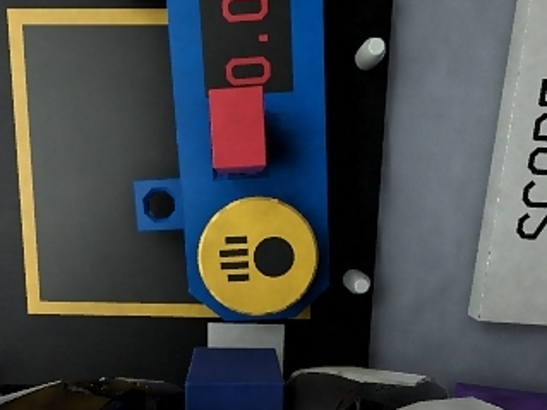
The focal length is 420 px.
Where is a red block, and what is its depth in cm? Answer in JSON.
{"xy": [242, 110], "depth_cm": 10.9}
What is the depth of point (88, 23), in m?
0.151
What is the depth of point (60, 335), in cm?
17.0
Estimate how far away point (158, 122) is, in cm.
15.5
